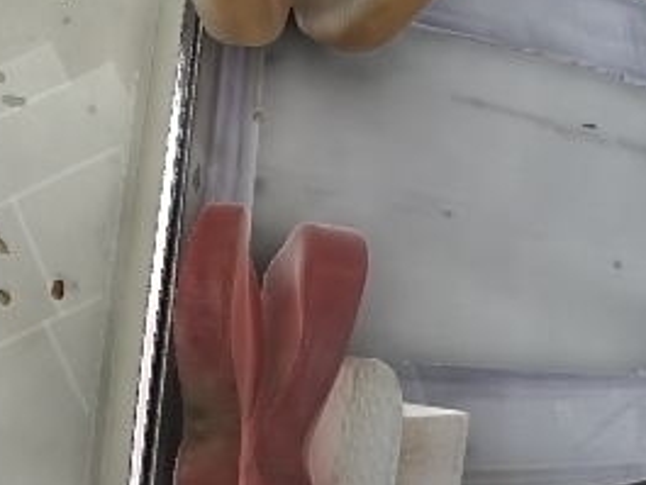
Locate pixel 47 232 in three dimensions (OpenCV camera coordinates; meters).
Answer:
(-0.072, -0.002, 0.155)

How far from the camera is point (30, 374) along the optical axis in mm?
149

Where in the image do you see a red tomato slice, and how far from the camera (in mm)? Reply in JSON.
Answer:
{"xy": [215, 279], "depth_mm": 111}

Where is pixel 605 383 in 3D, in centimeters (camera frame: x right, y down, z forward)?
(9.1, 4.4, 18.6)

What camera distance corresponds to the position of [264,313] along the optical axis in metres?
0.163

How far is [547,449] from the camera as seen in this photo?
17.9 centimetres

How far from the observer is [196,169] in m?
0.167

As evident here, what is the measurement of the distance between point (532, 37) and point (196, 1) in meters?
0.124

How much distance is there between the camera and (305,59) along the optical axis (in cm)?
18.1

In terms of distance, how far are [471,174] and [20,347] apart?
0.451 ft

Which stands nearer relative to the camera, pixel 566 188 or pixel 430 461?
pixel 430 461

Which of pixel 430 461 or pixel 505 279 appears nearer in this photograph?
pixel 430 461

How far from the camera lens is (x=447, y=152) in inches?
7.38

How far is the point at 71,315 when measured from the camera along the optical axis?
154mm

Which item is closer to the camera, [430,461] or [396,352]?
[430,461]

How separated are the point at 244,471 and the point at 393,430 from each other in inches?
2.06

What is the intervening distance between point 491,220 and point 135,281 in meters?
0.105

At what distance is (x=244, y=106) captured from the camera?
173mm
